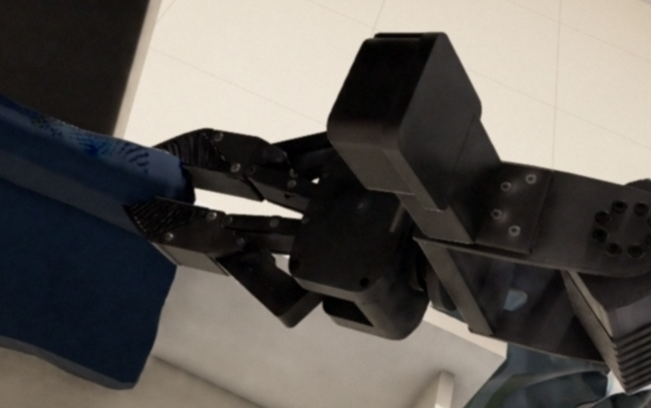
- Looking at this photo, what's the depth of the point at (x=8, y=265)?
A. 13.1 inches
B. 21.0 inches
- B.
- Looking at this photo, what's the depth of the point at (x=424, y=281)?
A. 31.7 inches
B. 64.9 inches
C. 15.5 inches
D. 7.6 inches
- C.
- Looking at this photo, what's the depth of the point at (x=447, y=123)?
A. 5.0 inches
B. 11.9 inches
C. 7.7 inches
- B.
